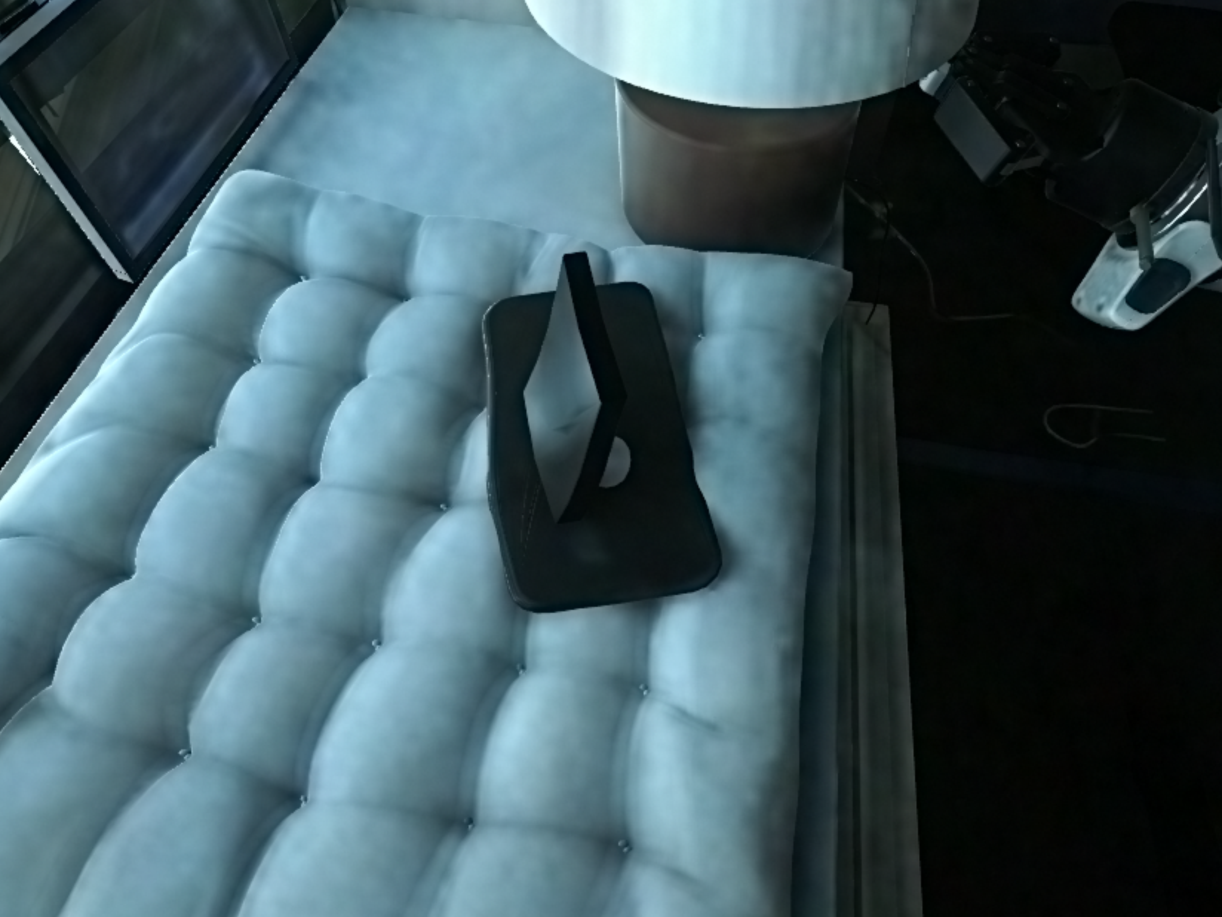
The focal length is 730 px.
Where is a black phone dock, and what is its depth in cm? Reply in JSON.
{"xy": [570, 405], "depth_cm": 32.3}
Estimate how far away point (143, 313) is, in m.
0.423
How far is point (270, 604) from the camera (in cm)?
33.7
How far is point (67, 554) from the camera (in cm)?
34.2
